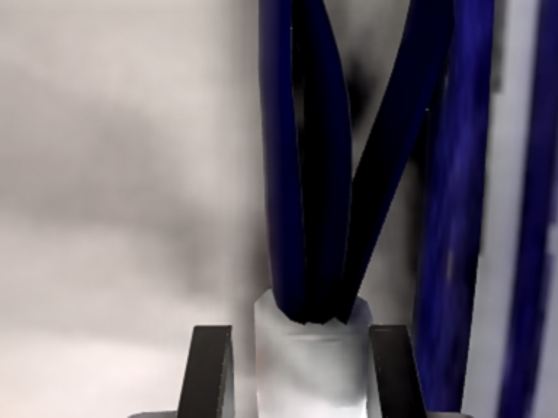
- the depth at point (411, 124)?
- The distance between the lens and point (411, 124) is 18.1 centimetres.
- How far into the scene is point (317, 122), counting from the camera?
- The image puts point (317, 122) at a depth of 18.1 centimetres.
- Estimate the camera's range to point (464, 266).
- The distance from the camera to point (464, 266) is 18.1 centimetres.
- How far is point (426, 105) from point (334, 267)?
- Between point (426, 105) and point (334, 267), the distance is 3.9 centimetres.
